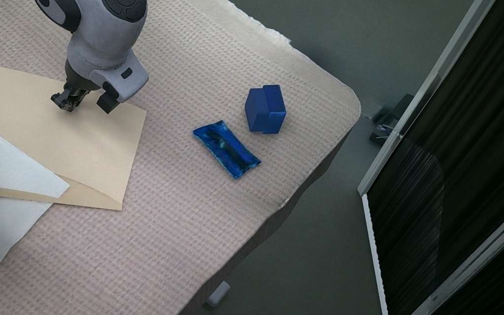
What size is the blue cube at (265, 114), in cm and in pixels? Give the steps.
Physical size ≈ 8.7 cm
Endpoints: (260, 88), (270, 133)
Size in the image = √((270 - 260)² + (133 - 88)²) = 46 px
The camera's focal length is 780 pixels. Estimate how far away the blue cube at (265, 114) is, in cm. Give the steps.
Distance from the camera = focal length × physical size / size in the image = 780 × 8.7 / 46 = 147.5 cm
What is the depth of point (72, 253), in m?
1.22
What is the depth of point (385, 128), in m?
2.39
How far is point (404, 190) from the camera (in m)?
2.01
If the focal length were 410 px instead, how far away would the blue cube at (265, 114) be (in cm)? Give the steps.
Distance from the camera = focal length × physical size / size in the image = 410 × 8.7 / 46 = 77.5 cm
